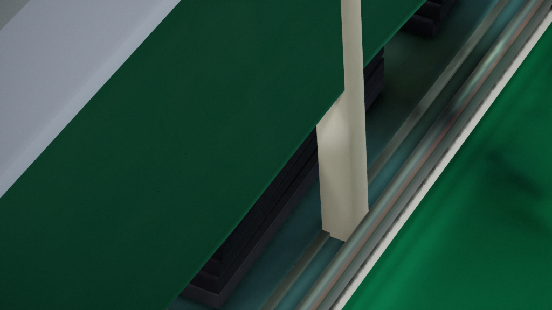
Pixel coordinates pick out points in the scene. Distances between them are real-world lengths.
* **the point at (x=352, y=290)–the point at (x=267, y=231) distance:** 0.11m
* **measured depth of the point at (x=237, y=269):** 2.44m
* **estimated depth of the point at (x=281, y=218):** 2.51m
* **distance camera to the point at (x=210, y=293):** 2.42m
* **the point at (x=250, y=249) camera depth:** 2.46m
